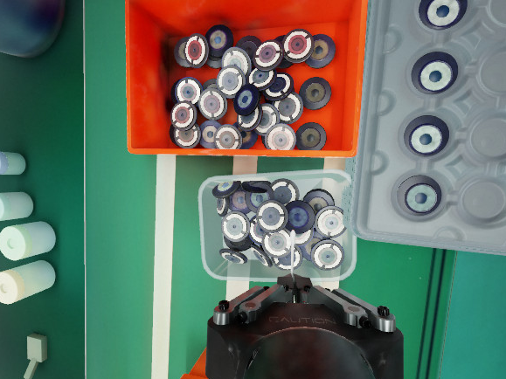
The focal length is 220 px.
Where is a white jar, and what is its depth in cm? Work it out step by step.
Location: (13, 285)
Endpoints: (18, 266), (28, 295)
Span in the image = √((28 − 18)² + (295 − 266)²) = 31 px
True span ≈ 6.2 cm
Depth = focal length × true span ÷ span in the image = 220 × 6.2 ÷ 31 = 44.0 cm
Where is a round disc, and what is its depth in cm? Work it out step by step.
Location: (441, 70)
Endpoints: (434, 51), (434, 94)
Span in the image = 94 − 51 = 43 px
True span ≈ 4.2 cm
Depth = focal length × true span ÷ span in the image = 220 × 4.2 ÷ 43 = 21.5 cm
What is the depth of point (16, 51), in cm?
41.7
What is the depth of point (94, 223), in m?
0.455
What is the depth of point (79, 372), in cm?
49.2
